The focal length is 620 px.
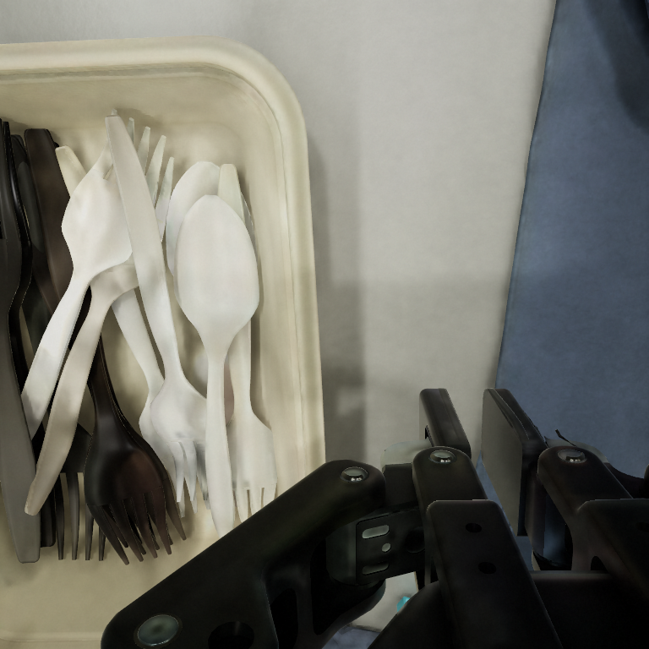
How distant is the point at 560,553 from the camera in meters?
0.123

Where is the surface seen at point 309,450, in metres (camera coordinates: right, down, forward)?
(-0.005, 0.042, 0.205)

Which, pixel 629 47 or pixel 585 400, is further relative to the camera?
pixel 585 400

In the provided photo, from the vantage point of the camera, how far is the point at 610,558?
3.54 inches

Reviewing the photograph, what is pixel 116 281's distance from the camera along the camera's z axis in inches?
8.74

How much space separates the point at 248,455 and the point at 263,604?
6.57 inches

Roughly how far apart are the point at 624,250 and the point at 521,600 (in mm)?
179

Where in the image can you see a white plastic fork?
[177,399]

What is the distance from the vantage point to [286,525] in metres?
0.103

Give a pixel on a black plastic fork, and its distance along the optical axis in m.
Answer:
(112, 444), 0.237 m

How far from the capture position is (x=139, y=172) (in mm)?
200

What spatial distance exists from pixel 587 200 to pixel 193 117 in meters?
0.140

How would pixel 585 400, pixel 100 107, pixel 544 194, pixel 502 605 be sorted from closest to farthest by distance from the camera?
pixel 502 605
pixel 100 107
pixel 544 194
pixel 585 400

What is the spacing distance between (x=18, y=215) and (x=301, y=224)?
0.327 ft

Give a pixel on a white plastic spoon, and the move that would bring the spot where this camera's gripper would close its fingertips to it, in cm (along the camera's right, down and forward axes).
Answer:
(222, 302), offset (-7.4, -3.5, 5.0)

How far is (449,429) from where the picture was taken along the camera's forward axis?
0.459ft

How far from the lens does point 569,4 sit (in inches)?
7.76

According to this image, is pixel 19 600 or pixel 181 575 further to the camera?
pixel 19 600

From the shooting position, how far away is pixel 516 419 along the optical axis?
143mm

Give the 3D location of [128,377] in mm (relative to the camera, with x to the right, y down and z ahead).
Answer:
(-80, 22, 252)
